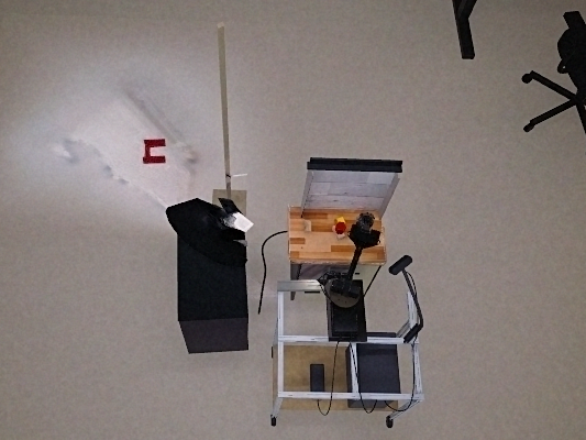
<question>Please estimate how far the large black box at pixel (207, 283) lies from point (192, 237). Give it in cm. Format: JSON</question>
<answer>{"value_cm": 21}</answer>
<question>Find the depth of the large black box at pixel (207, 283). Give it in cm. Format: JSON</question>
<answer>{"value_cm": 243}</answer>
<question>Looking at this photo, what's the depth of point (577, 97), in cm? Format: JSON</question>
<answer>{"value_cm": 348}</answer>
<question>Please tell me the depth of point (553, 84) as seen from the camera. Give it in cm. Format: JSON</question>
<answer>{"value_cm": 356}</answer>
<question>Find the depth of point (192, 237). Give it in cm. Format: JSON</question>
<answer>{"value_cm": 249}</answer>
